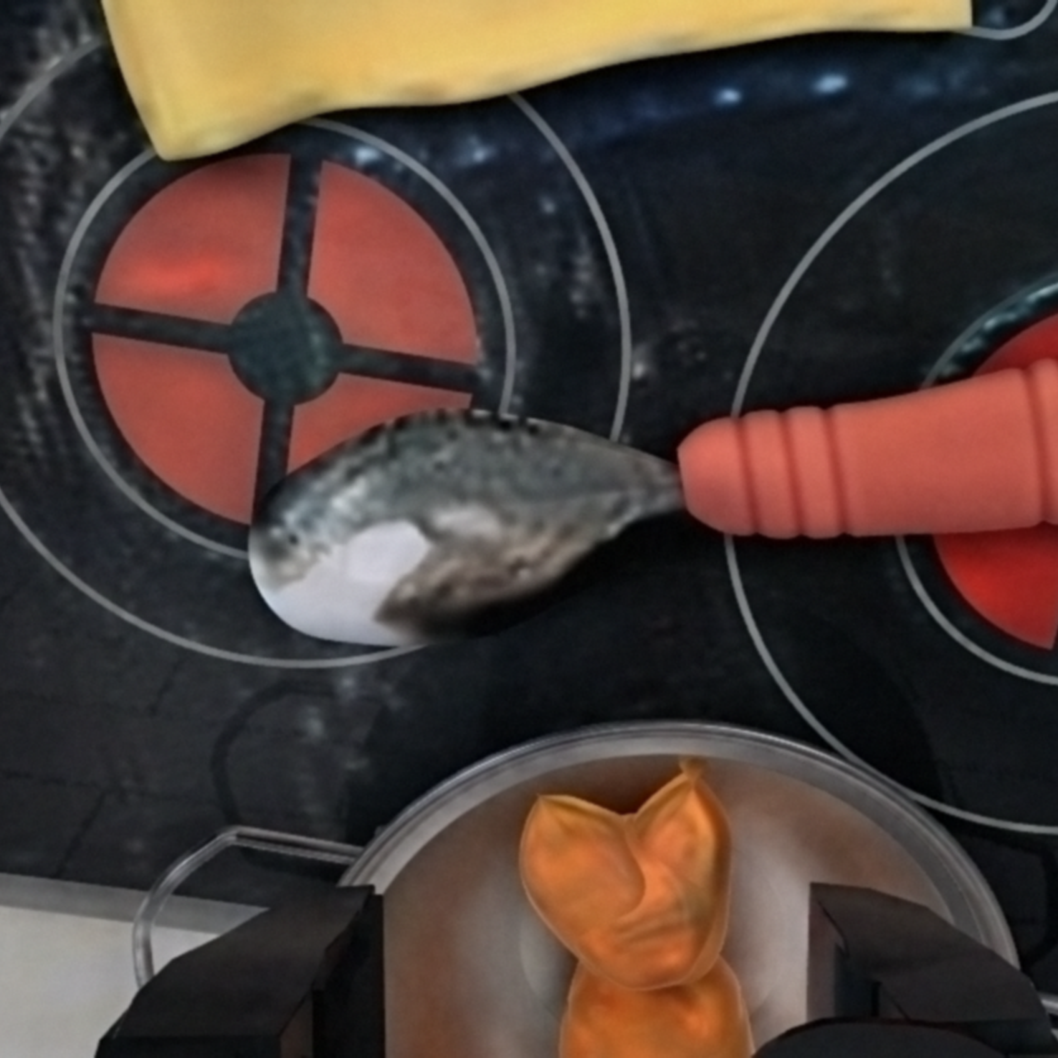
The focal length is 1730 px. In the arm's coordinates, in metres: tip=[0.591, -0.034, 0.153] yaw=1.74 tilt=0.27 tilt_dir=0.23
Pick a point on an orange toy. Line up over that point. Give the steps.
Orange toy: pixel (658, 883)
Spot straight below the gripper: (595, 749)
Gap right in the picture ≈ 0.008 m
Gap up in the picture ≈ -0.013 m
Picture right, in the arm's axes = (cos(yaw), sin(yaw)) = (cos(1.74), sin(1.74)) = (-0.168, 0.986)
Picture up, in the arm's axes = (-sin(yaw), cos(yaw)) = (-0.986, -0.168)
Move = gap right * picture right + gap up * picture up = 0.008 * (-0.168, 0.986) + (-0.013) * (-0.986, -0.168) = (0.011, 0.010) m
Goal = tip + move = (0.591, -0.034) + (0.011, 0.010) = (0.602, -0.024) m
Length of the move = sqrt(0.011^2 + 0.010^2) = 0.015 m
Lined up already (within 0.02 m)? 0.015 < 0.02, so yes
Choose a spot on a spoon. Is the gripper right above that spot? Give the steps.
Spoon: pixel (362, 521)
Spot straight below the gripper: (595, 749)
Gap right in the picture ≈ -0.031 m
Gap up in the picture ≈ 0.033 m
Picture right, in the arm's axes = (cos(yaw), sin(yaw)) = (cos(1.74), sin(1.74)) = (-0.168, 0.986)
Picture up, in the arm's axes = (-sin(yaw), cos(yaw)) = (-0.986, -0.168)
Move = gap right * picture right + gap up * picture up = -0.031 * (-0.168, 0.986) + 0.033 * (-0.986, -0.168) = (-0.027, -0.036) m
Goal = tip + move = (0.591, -0.034) + (-0.027, -0.036) = (0.564, -0.070) m
Length of the move = sqrt((-0.027)^2 + (-0.036)^2) = 0.045 m
Lined up (within 0.02 m)? 0.045 >= 0.02, so no
